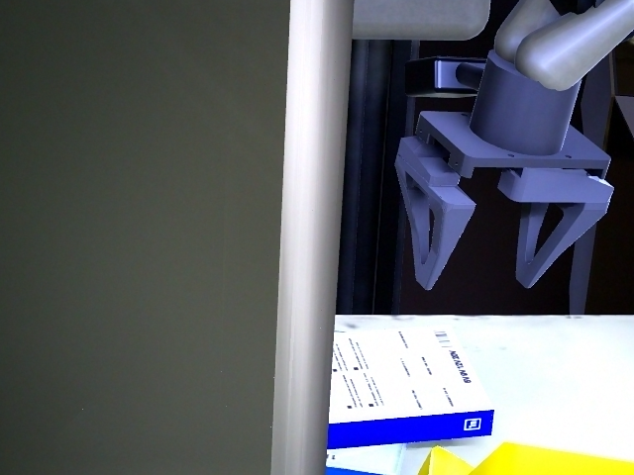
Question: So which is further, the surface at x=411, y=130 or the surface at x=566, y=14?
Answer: surface at x=411, y=130

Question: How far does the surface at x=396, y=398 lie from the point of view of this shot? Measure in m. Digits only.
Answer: 1.107

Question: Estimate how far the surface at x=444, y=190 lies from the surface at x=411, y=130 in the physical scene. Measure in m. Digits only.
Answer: 0.476

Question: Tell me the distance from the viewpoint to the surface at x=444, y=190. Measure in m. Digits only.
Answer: 1.042

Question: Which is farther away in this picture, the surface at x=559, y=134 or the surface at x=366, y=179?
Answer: surface at x=366, y=179

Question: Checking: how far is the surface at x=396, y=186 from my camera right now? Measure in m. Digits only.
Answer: 1.520

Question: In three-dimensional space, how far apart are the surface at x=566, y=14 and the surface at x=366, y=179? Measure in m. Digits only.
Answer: 0.525

